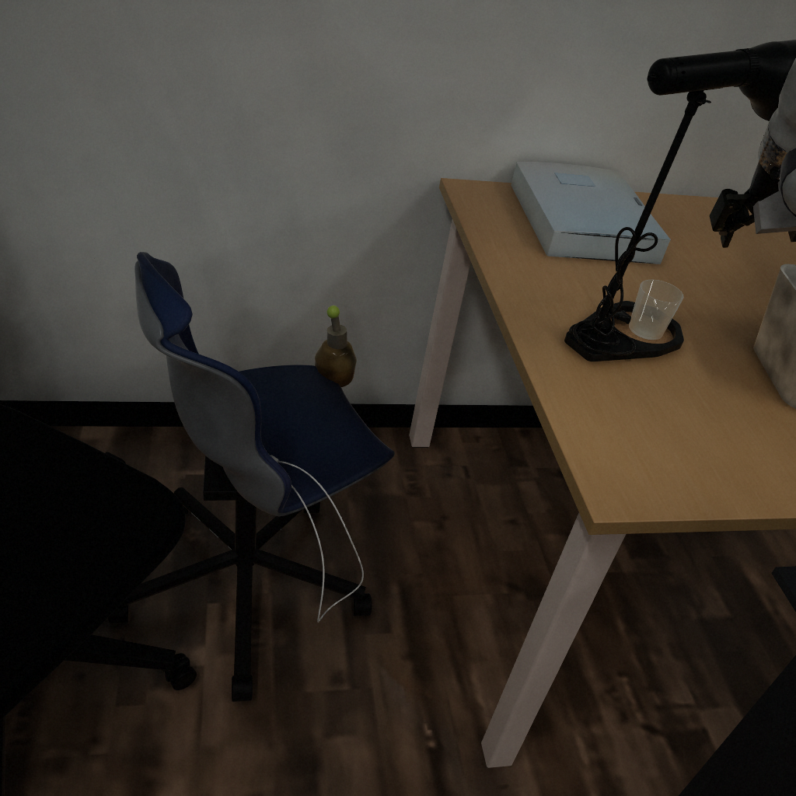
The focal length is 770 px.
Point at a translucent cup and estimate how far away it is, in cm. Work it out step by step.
Location: (646, 310)
Opposite edges: (639, 336), (666, 282)
Apparent size = √((666 - 639)² + (336 - 282)²) = 60 px
Real size ≈ 10.4 cm
Distance = focal length × real size / apparent size = 770 × 10.4 / 60 = 133.5 cm
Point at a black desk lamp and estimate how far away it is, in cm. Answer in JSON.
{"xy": [762, 80], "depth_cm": 102.6}
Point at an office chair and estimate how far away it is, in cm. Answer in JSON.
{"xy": [319, 436], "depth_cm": 147.8}
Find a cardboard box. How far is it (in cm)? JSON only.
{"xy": [563, 217], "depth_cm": 153.1}
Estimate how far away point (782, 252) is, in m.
1.686
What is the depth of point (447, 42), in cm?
156.6
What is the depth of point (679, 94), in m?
1.711
